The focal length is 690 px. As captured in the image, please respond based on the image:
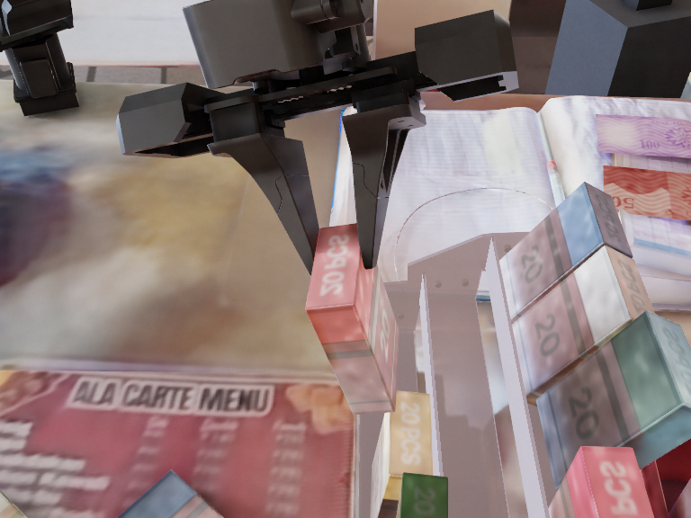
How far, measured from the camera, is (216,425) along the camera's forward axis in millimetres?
483

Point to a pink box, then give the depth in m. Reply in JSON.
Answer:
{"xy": [371, 350], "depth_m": 0.324}

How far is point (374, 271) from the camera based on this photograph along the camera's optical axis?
0.352m

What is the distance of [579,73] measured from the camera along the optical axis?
3.411 ft

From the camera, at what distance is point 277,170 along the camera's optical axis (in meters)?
0.324

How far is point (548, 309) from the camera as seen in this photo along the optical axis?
0.407m

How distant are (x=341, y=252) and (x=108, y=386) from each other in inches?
10.42

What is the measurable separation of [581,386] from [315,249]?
6.13 inches

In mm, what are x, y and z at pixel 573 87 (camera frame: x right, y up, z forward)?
(350, 263, 1063)

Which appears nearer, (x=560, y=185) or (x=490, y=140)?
(x=560, y=185)

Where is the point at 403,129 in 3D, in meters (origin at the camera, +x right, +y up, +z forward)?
(0.029, 0.064, 0.345)

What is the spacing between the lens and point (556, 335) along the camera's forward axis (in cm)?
39.1

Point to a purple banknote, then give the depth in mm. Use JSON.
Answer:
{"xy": [661, 144], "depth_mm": 646}

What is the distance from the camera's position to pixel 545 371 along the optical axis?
15.28 inches

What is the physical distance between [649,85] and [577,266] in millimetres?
727

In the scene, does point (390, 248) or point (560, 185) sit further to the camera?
point (560, 185)

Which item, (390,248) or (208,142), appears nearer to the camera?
(208,142)

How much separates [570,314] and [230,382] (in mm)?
250

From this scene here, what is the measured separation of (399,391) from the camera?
397 millimetres
